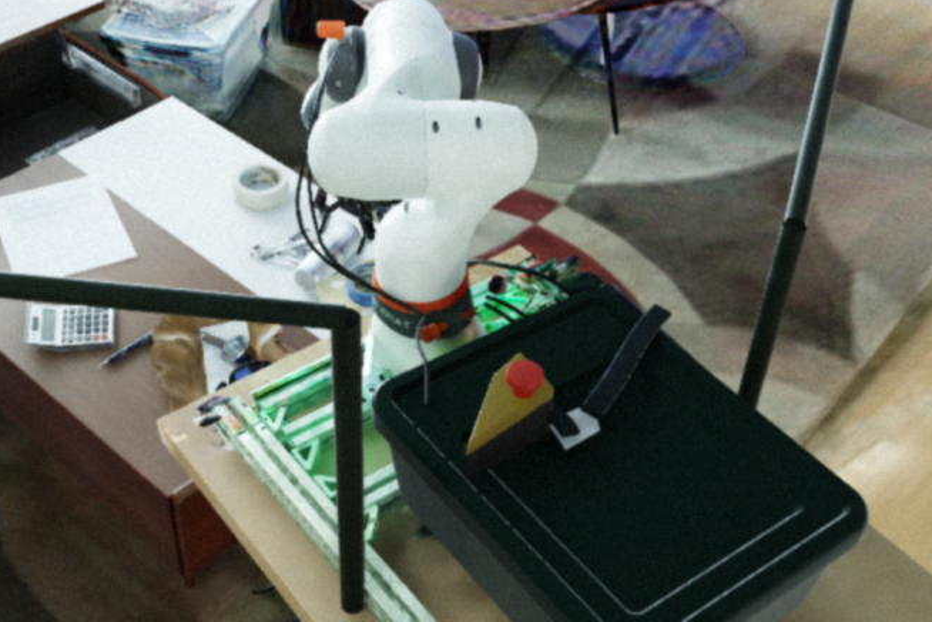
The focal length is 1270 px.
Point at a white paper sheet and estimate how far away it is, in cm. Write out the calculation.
Pixel: (54, 230)
Endpoints: (3, 243), (118, 214)
Size in pixels = √((118 - 3)² + (243 - 214)²) = 119 px
Real size ≈ 21.5 cm
Distance from the camera = focal length × real size / size in pixels = 1270 × 21.5 / 119 = 229.5 cm
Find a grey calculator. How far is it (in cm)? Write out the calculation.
Pixel: (59, 337)
Endpoints: (25, 325), (113, 330)
Size in pixels = √((113 - 25)² + (330 - 325)²) = 88 px
Real size ≈ 14.5 cm
Distance from the camera = focal length × real size / size in pixels = 1270 × 14.5 / 88 = 209.3 cm
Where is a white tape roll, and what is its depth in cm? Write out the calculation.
Pixel: (242, 196)
Endpoints: (232, 186), (289, 186)
Size in pixels = 289 - 232 = 57 px
Real size ≈ 10.8 cm
Distance from the camera = focal length × real size / size in pixels = 1270 × 10.8 / 57 = 240.6 cm
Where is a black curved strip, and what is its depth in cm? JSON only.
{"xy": [624, 354], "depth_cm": 141.8}
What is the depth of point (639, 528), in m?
1.272
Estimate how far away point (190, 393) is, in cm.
204.3
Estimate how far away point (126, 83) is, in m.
2.792
